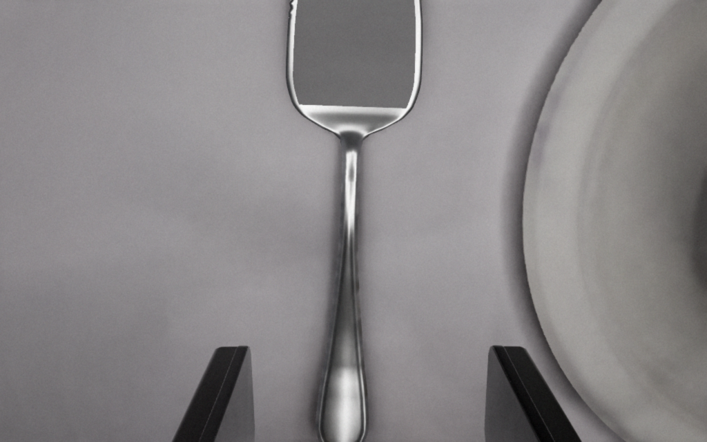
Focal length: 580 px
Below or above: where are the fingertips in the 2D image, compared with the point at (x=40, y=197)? Below
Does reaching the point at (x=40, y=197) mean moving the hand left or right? left
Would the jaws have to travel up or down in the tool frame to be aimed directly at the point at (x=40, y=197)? up
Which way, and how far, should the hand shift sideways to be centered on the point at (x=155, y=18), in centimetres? left: 7.0
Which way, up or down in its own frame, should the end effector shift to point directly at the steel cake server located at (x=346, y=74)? up
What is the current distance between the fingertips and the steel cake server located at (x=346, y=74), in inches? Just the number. 4.6
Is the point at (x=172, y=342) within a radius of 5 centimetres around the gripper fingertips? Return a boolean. False
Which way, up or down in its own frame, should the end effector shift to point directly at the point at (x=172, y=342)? down
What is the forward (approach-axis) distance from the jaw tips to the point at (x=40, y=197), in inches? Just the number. 4.1
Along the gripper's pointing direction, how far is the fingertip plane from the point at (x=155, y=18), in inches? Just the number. 4.3
